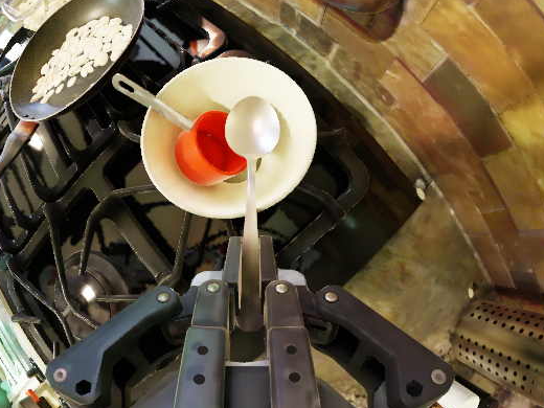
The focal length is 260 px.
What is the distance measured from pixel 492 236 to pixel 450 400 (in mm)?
206

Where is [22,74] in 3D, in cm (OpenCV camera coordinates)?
(-32.0, -18.0, 20.0)

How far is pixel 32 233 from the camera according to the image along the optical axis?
0.762 feet

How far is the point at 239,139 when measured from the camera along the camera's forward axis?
0.601 ft

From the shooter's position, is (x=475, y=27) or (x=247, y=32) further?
(x=247, y=32)

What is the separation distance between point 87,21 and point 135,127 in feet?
0.653

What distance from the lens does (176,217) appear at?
10.60 inches

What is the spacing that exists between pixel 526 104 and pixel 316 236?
0.750ft

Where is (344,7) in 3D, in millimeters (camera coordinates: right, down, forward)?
(59, -153, 159)

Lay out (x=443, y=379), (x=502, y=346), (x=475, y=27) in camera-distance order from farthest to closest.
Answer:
1. (x=502, y=346)
2. (x=475, y=27)
3. (x=443, y=379)

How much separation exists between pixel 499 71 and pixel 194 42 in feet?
1.134

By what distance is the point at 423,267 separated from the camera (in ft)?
0.928

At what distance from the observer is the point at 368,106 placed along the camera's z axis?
30.5cm

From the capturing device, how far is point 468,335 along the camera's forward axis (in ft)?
0.802

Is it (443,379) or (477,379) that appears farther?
(477,379)

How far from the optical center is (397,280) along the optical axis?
27.9cm

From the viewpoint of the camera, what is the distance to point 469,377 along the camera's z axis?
266 mm
